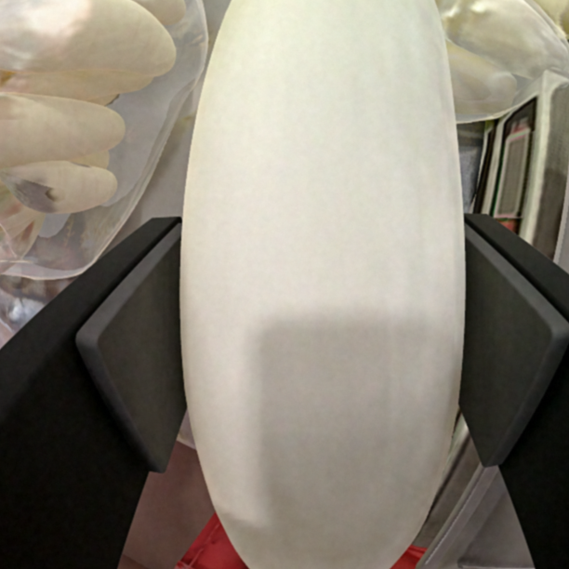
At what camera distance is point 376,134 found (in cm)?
3.3

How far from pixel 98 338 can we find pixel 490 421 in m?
0.051

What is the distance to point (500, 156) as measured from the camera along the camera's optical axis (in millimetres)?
189

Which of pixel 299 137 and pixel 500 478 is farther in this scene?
pixel 500 478

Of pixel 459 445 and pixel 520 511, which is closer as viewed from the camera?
pixel 520 511

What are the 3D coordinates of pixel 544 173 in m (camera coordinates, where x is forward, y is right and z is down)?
(0.149, 0.147, -0.061)

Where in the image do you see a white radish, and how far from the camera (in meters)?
(356, 360), 0.032 meters

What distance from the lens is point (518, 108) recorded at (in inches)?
6.77

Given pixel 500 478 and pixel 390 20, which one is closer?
pixel 390 20

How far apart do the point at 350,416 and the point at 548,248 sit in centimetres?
18.5

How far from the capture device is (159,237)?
5.5cm

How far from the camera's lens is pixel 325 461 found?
0.033 meters

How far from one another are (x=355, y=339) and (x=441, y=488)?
0.198 meters

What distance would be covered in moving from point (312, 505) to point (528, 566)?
0.226m

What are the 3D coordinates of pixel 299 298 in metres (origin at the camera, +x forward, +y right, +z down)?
(0.033, 0.001, 0.001)

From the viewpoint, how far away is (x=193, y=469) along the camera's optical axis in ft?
3.919

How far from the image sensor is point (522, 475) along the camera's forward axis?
0.113 feet

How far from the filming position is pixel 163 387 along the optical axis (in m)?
0.048
